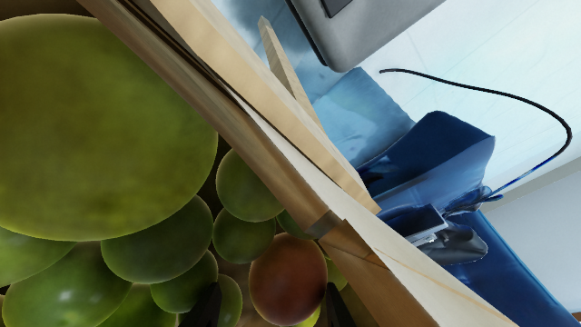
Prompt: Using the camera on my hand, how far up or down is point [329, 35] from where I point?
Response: up: 13.6 centimetres

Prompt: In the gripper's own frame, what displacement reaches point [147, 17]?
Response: left: 3.7 centimetres; up: 11.9 centimetres; forward: 1.8 centimetres

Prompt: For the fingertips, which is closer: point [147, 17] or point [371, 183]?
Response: point [147, 17]

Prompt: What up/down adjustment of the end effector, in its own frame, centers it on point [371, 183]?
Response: down: 12.4 centimetres

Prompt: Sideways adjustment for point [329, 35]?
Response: right: 8.6 centimetres

